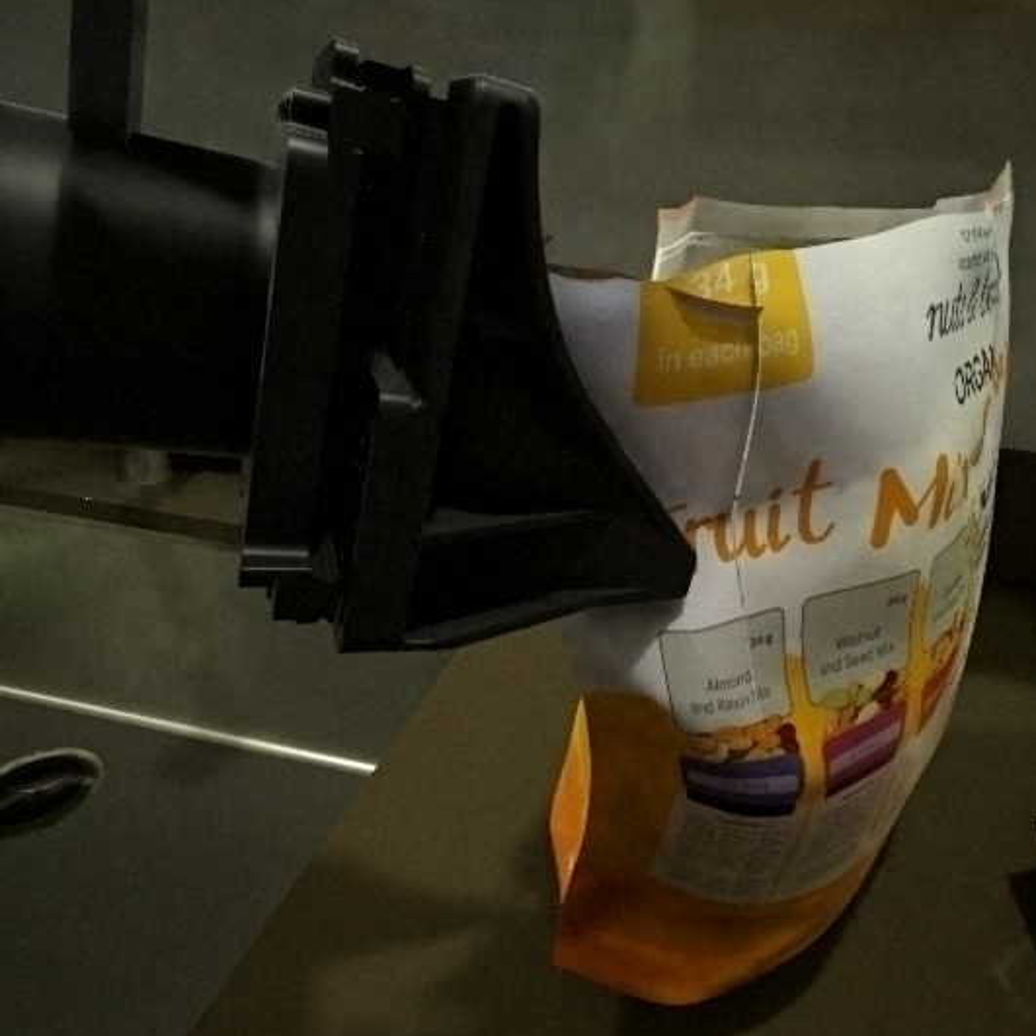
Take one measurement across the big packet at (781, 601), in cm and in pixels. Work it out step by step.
True size ~ 25.0 cm
Opposite edges: (779, 206), (784, 961)
Size in the image = sqrt((784 - 779)**2 + (961 - 206)**2) = 755 px
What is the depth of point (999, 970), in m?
0.327
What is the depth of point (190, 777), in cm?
67.6
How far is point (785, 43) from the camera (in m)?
0.591
